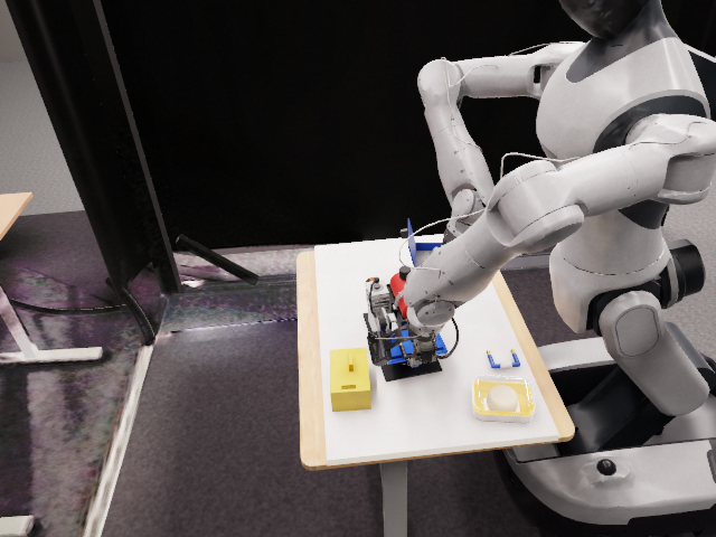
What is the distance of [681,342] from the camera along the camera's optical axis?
1575 mm

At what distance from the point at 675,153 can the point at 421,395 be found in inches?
29.15

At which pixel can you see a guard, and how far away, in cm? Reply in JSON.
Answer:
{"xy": [349, 367], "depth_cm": 133.7}

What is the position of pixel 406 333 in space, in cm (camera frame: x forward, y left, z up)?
(139.6, -11.5, -15.4)

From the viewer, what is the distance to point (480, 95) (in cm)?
140.3

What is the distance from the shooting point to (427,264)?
103.7 cm

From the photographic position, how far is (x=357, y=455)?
1.241 m

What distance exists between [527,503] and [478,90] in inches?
43.82

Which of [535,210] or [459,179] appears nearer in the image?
[535,210]

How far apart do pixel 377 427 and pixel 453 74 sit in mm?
822

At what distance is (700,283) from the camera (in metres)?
1.367

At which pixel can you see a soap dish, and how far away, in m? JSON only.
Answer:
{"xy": [490, 417], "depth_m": 1.284}

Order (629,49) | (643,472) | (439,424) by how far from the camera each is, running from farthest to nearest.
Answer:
(643,472) > (439,424) > (629,49)

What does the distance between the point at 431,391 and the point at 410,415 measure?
3.47 inches

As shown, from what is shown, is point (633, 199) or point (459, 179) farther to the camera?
point (459, 179)

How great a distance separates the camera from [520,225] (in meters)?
0.846

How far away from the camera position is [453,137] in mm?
1365

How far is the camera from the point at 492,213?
2.974 ft

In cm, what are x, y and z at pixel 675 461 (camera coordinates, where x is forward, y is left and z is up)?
(153.5, -82.3, -50.1)
